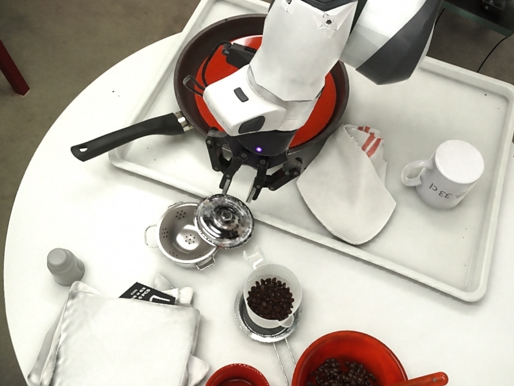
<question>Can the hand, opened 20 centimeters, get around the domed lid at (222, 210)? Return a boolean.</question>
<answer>true</answer>
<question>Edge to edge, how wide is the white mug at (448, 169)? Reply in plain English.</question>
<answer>Measured across, the white mug at (448, 169) comes to 8.2 centimeters.</answer>
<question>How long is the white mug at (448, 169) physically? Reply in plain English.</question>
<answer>From one end to the other, the white mug at (448, 169) is roughly 12.3 centimeters.</answer>
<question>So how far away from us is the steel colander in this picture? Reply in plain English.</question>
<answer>In this image, the depth of the steel colander is roughly 85.2 centimeters.</answer>
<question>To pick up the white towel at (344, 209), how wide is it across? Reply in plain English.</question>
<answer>The white towel at (344, 209) measures 16.0 centimeters across.</answer>
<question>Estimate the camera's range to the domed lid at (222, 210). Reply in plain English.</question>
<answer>The z-distance from the camera to the domed lid at (222, 210) is 84.0 centimeters.</answer>
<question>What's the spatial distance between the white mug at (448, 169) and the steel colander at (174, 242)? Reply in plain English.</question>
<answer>The distance from the white mug at (448, 169) to the steel colander at (174, 242) is 44.7 centimeters.</answer>
